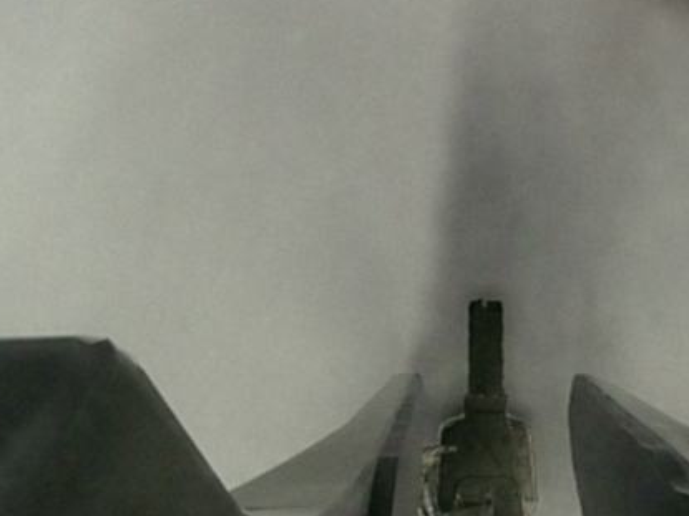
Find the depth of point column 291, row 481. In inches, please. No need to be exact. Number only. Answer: 3
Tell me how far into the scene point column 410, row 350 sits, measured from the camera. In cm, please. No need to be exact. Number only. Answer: 15
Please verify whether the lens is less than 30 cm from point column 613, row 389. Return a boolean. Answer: True
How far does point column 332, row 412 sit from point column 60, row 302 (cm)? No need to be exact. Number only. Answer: 6
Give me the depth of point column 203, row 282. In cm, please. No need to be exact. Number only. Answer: 15
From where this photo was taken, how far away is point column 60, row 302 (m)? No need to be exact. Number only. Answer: 0.15
